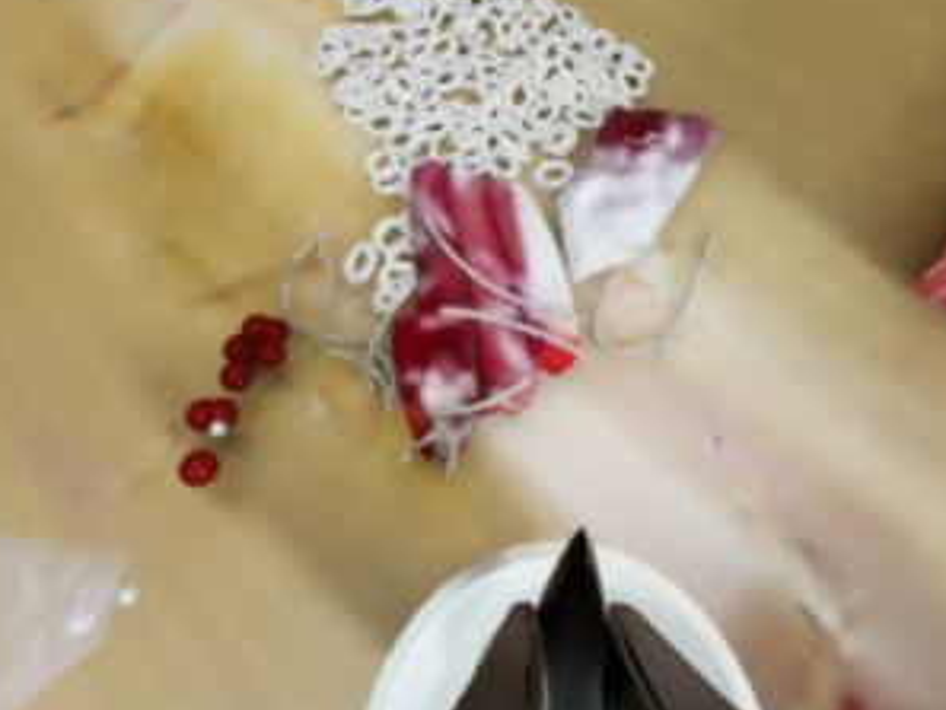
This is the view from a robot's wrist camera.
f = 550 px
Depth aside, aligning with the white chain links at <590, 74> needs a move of 0.027 m to the right and 0.132 m up.
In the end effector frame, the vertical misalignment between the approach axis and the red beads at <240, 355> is 0.017 m up.
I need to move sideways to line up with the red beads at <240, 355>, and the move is 0.102 m to the left.
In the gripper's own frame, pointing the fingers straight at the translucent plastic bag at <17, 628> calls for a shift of 0.154 m to the left and 0.055 m down.
